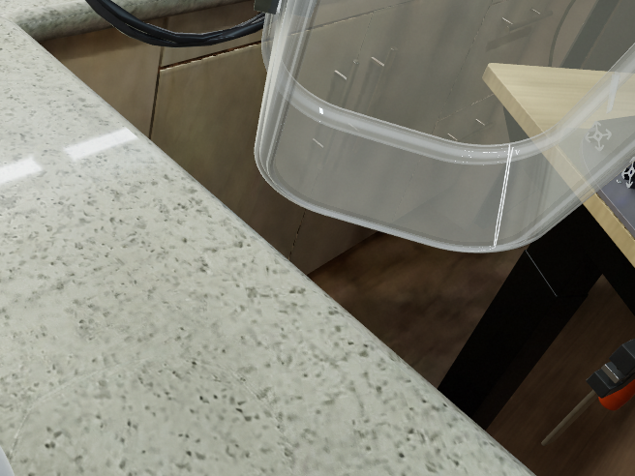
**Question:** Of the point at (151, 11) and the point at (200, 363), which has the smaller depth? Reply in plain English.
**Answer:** The point at (200, 363) is in front.

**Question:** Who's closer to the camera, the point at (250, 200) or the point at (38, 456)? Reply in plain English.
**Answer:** I'd say the point at (38, 456).

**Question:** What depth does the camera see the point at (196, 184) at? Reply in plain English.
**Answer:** 485 millimeters or so.

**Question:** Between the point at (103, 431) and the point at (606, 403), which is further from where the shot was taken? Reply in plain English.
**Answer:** The point at (606, 403) is the farther one.

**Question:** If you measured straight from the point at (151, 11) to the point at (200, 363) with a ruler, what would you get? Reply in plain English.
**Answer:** Close to 436 millimeters.

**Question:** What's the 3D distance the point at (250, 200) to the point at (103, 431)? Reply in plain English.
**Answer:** Approximately 817 millimeters.

